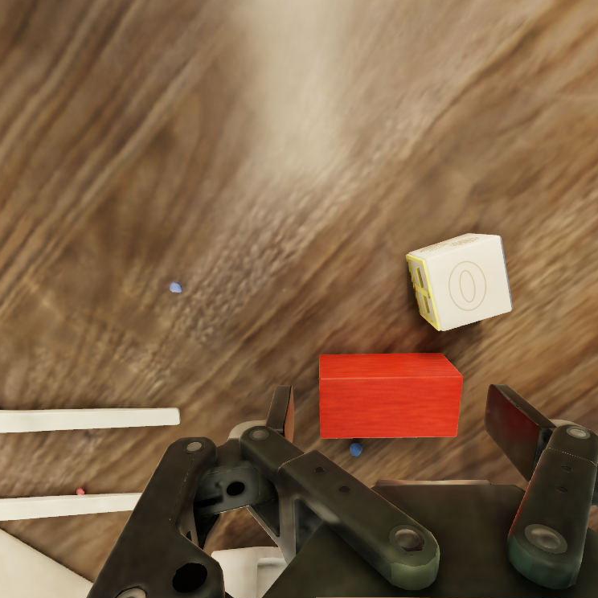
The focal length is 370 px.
the red block at pixel (345, 401)_width (centimetres): 3.9
the red block at pixel (345, 401) actual length (centimetres): 6.0
width of the small wooden cube (centimetres): 4.1
measured distance the small wooden cube at pixel (472, 276) to the red block at pixel (345, 401) (centimetres): 7.1
the red block at pixel (345, 401) distance from lens (centimetres): 15.9
